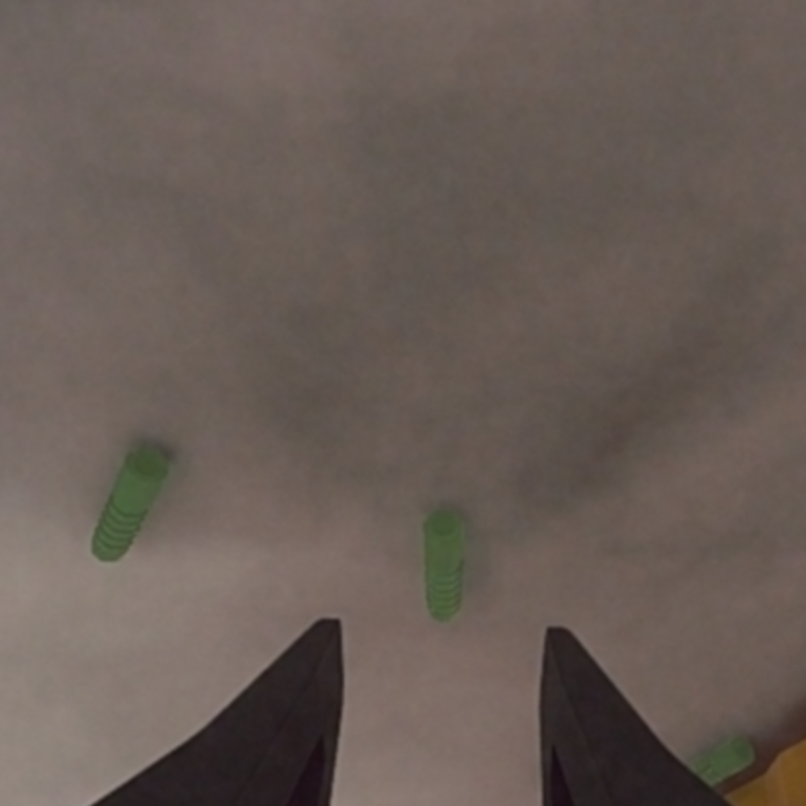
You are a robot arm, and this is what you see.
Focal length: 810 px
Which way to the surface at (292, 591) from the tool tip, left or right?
The surface at (292, 591)? left.
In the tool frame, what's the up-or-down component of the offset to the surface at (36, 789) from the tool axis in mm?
Around 112 mm down, I think.
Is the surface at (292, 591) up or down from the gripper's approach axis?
Move the gripper down.
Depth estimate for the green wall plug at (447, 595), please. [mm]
About 128 mm from the camera.
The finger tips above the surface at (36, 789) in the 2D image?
Yes.
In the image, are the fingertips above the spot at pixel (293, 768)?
Yes.
